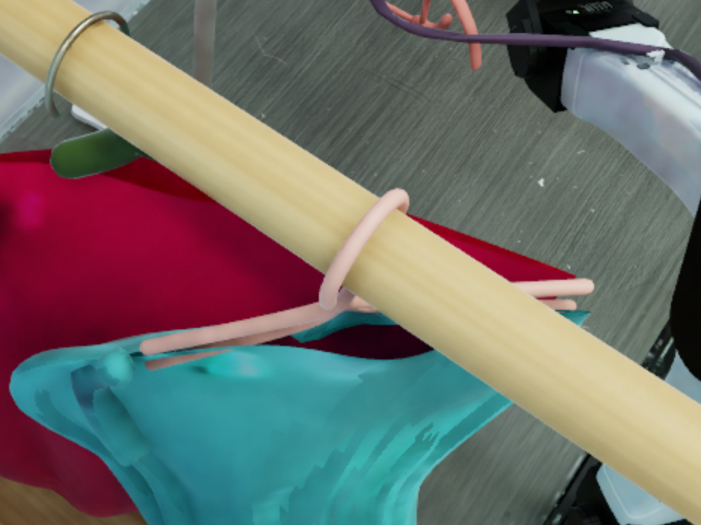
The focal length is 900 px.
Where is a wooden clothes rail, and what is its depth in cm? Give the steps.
Position in the image: (471, 300)
Opposite edges: (535, 416), (590, 334)
Apparent span = sqrt((590 - 535)^2 + (416 - 334)^2) = 99 px
Real span: about 3.0 cm
Distance from the camera = focal length * real span / apparent span = 900 * 3.0 / 99 = 27.3 cm
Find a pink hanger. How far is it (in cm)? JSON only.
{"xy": [459, 5], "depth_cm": 59.9}
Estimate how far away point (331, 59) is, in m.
1.062
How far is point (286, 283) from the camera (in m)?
0.454
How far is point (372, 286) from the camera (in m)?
0.290
